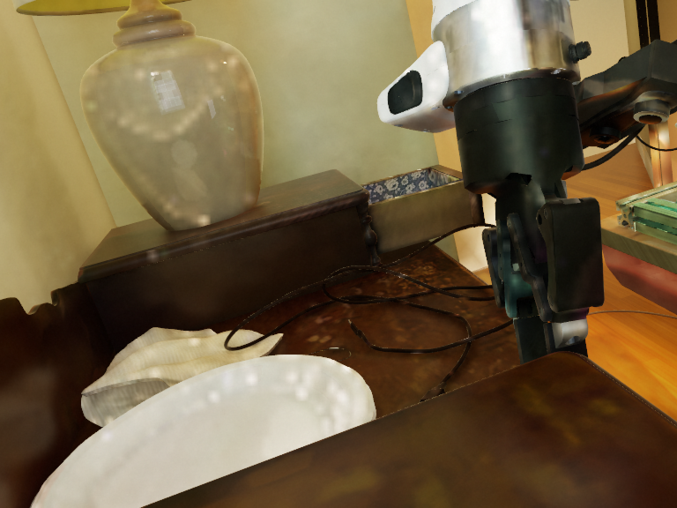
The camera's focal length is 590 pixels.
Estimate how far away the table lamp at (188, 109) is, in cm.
77.1
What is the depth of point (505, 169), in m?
0.342
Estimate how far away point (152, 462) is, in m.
0.472
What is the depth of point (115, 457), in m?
0.486
